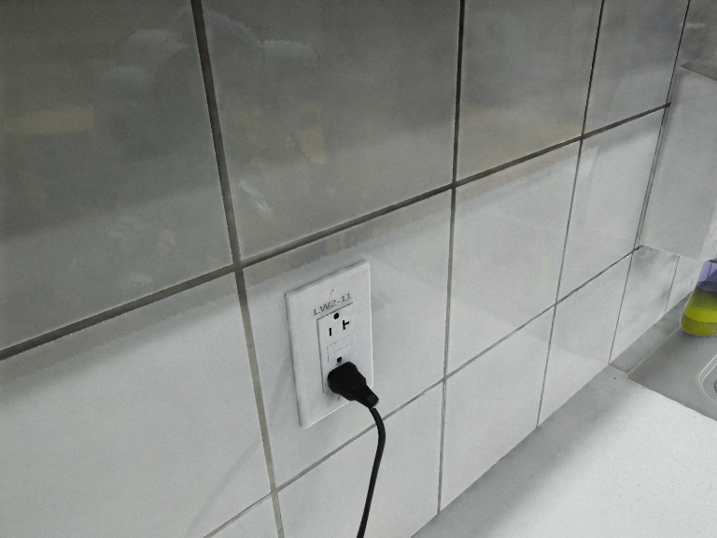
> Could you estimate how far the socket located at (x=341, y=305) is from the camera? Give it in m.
Roughly 0.398 m
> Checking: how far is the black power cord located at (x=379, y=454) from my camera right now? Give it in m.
Roughly 0.392 m
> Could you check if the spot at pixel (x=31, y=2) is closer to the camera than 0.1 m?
Nope
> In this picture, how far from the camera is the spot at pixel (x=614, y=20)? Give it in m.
Roughly 0.529 m
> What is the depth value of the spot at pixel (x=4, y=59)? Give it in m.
Roughly 0.223 m
